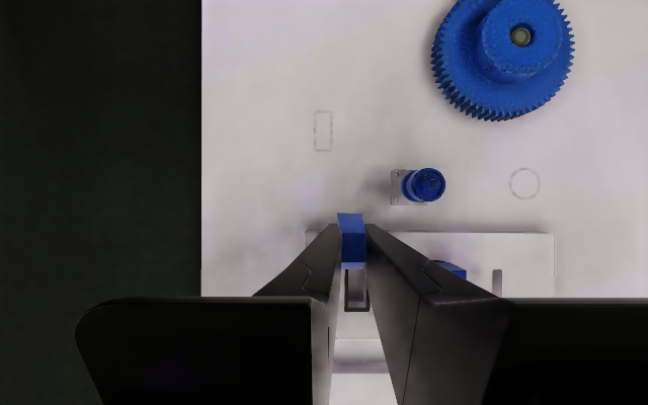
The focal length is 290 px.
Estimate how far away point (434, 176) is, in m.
0.116
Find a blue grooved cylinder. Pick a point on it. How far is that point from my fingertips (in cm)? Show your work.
Where the fingertips would meet: at (347, 236), depth ≈ 10.9 cm
Blue grooved cylinder: at (415, 185), depth ≈ 11.6 cm
Ahead = object depth - fingertip depth = 11.6 - 10.9 = 0.7 cm
Right of the fingertips ≈ 2.8 cm
Down from the fingertips ≈ -2.0 cm
Total distance = √(ahead² + right² + down²) = √(0.7² + 2.8² + (-2.0)²) = 3.5 cm
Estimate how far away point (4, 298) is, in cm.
14.8
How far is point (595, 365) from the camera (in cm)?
3.6
